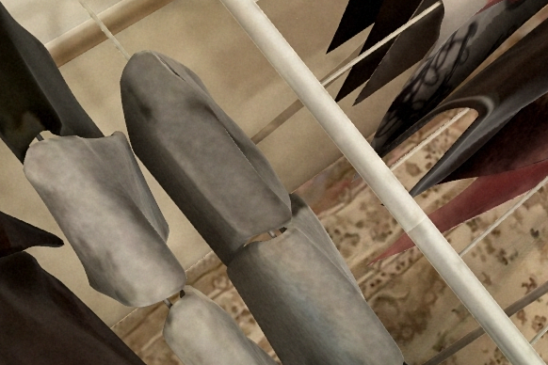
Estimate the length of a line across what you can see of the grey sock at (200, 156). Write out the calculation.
Actual size ≈ 10.7 cm
Edges: (126, 64), (262, 233)
Size in pixels = √((262 − 126)² + (233 − 64)²) = 217 px
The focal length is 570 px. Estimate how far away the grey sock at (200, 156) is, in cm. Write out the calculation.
Depth = focal length × actual size ÷ size in pixels = 570 × 10.7 ÷ 217 = 28.1 cm
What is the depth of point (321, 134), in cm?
107.8
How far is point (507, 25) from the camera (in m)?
0.519
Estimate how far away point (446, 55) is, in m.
0.420
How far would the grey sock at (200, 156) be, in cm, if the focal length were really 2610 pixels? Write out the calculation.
Depth = focal length × actual size ÷ size in pixels = 2610 × 10.7 ÷ 217 = 128.7 cm
